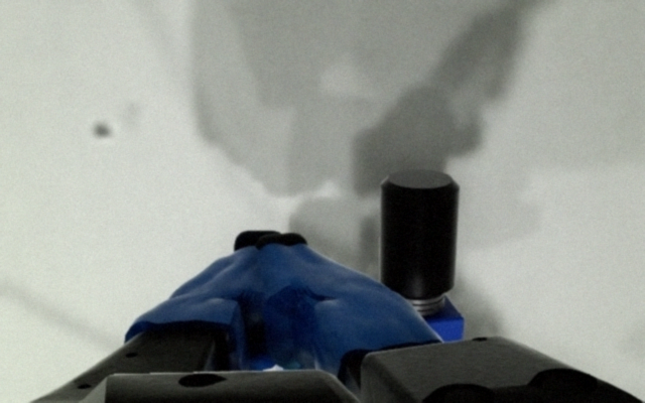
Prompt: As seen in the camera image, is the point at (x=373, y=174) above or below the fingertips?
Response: above

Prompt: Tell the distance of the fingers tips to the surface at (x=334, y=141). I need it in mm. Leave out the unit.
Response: 39

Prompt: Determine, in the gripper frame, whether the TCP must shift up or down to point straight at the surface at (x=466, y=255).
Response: down

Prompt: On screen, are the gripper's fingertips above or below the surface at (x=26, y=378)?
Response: above

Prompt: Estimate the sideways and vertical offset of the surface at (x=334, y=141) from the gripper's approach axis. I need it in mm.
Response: 1 to the left, 17 up

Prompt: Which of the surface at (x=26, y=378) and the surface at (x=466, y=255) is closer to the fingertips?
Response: surface at (x=466, y=255)

